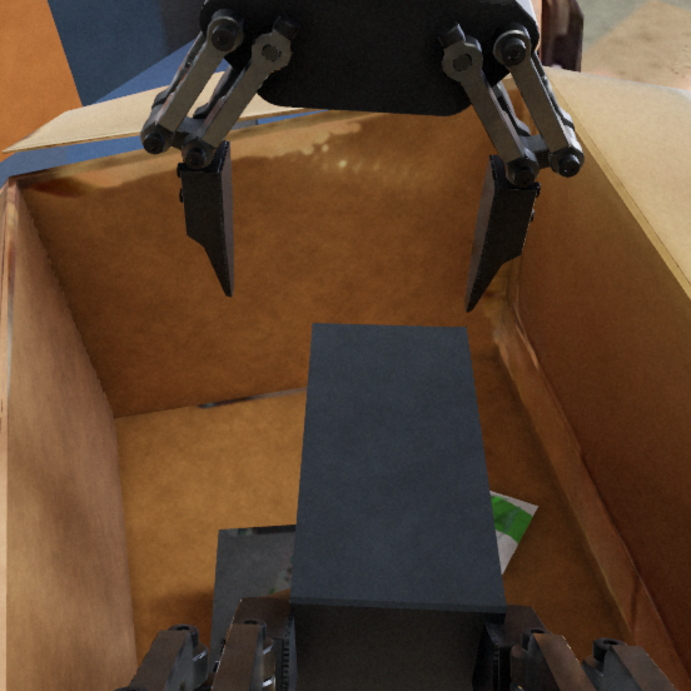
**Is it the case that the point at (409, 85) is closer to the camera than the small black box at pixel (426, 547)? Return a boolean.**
false

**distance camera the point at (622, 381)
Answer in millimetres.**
approx. 492 mm

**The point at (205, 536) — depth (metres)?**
approx. 0.636 m

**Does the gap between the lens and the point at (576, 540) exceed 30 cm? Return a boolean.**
true

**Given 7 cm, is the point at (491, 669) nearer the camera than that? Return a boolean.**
false

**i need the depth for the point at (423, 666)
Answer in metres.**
approx. 0.197 m

